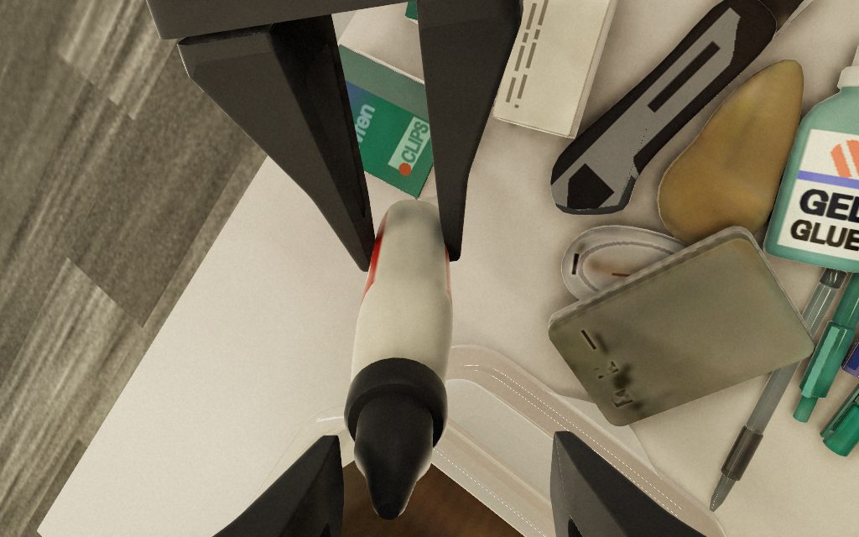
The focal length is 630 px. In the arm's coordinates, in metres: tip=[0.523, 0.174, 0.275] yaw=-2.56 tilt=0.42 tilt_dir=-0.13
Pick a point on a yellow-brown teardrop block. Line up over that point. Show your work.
Yellow-brown teardrop block: at (740, 135)
Spot straight below the gripper: (575, 264)
Gap right in the picture ≈ 0.072 m
Gap up in the picture ≈ 0.062 m
Picture right, in the arm's axes = (cos(yaw), sin(yaw)) = (cos(-2.56), sin(-2.56)) = (-0.836, -0.549)
Picture up, in the arm's axes = (-sin(yaw), cos(yaw)) = (0.549, -0.836)
Move = gap right × picture right + gap up × picture up = 0.072 × (-0.836, -0.549) + 0.062 × (0.549, -0.836) = (-0.026, -0.091) m
Target = tip + move = (0.523, 0.174) + (-0.026, -0.091) = (0.497, 0.083) m
Length of the move = √((-0.026)² + (-0.091)²) = 0.095 m
Already lined up (within 0.02 m)? 0.095 ≥ 0.02, so no
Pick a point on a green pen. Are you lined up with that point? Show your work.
Green pen: at (814, 386)
Spot straight below the gripper: (575, 264)
Gap right in the picture ≈ 0.111 m
Gap up in the picture ≈ -0.055 m
Picture right, in the arm's axes = (cos(yaw), sin(yaw)) = (cos(-2.56), sin(-2.56)) = (-0.836, -0.549)
Picture up, in the arm's axes = (-sin(yaw), cos(yaw)) = (0.549, -0.836)
Move = gap right × picture right + gap up × picture up = 0.111 × (-0.836, -0.549) + (-0.055) × (0.549, -0.836) = (-0.123, -0.015) m
Target = tip + move = (0.523, 0.174) + (-0.123, -0.015) = (0.400, 0.159) m
Length of the move = √((-0.123)² + (-0.015)²) = 0.124 m
Lined up (within 0.02 m)? 0.124 ≥ 0.02, so no
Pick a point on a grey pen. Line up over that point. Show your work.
Grey pen: at (749, 438)
Spot straight below the gripper: (575, 264)
Gap right in the picture ≈ 0.085 m
Gap up in the picture ≈ -0.085 m
Picture right, in the arm's axes = (cos(yaw), sin(yaw)) = (cos(-2.56), sin(-2.56)) = (-0.836, -0.549)
Picture up, in the arm's axes = (-sin(yaw), cos(yaw)) = (0.549, -0.836)
Move = gap right × picture right + gap up × picture up = 0.085 × (-0.836, -0.549) + (-0.085) × (0.549, -0.836) = (-0.118, 0.024) m
Target = tip + move = (0.523, 0.174) + (-0.118, 0.024) = (0.405, 0.198) m
Length of the move = √((-0.118)² + 0.024²) = 0.120 m
Already lined up (within 0.02 m)? 0.120 ≥ 0.02, so no
